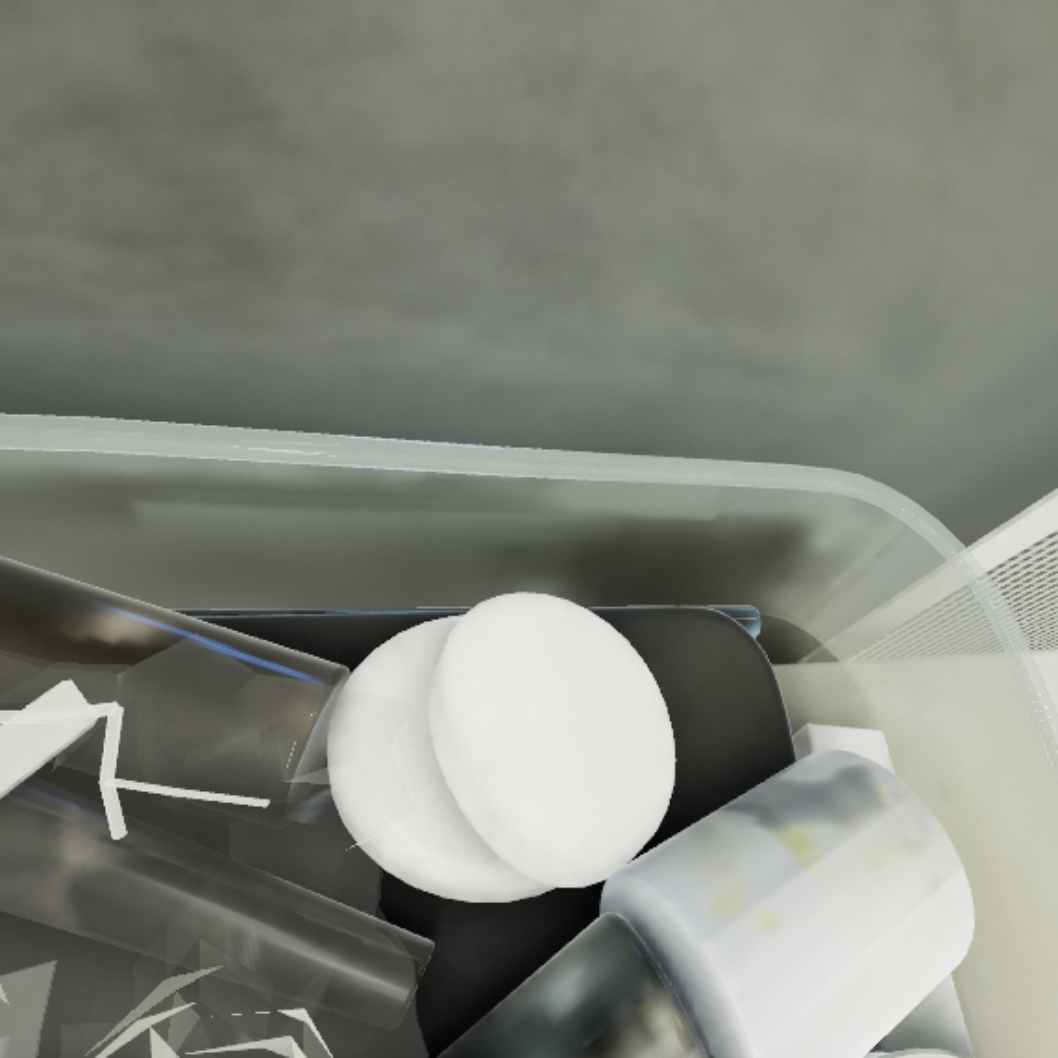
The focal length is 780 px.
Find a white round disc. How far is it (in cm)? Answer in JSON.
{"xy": [579, 775], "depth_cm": 9.2}
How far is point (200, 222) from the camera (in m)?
0.086
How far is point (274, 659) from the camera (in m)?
0.102
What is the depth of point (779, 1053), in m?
0.078
